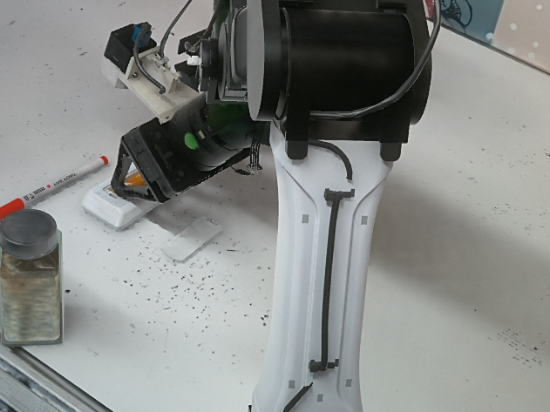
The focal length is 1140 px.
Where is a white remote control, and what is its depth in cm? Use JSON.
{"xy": [117, 211], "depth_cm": 102.1}
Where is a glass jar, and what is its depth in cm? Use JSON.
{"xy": [37, 304], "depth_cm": 88.4}
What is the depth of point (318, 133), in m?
0.617
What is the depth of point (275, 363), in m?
0.663
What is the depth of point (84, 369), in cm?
90.2
